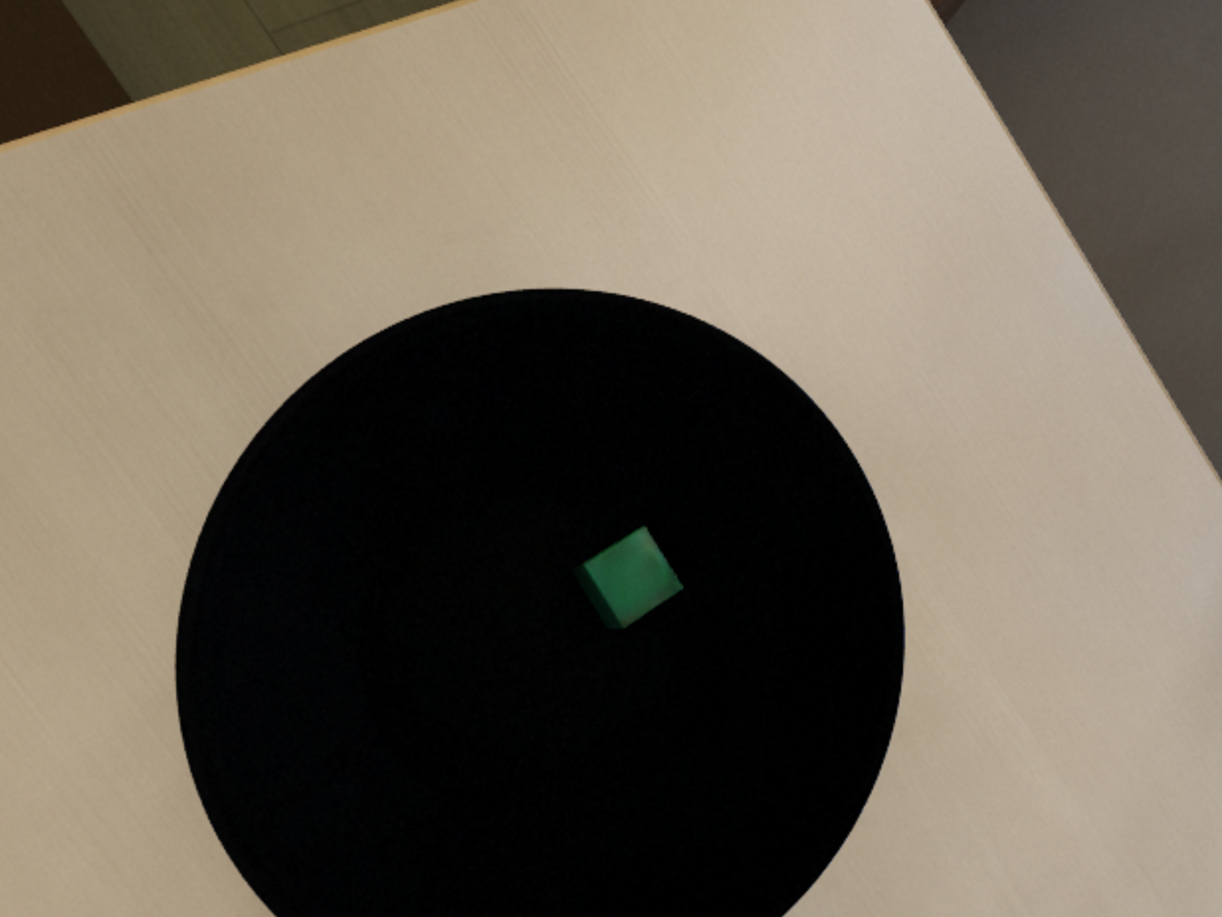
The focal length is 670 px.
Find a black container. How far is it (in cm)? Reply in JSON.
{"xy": [430, 759], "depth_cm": 17.8}
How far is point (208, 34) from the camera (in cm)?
90.6
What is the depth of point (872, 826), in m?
0.217
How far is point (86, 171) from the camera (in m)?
0.180
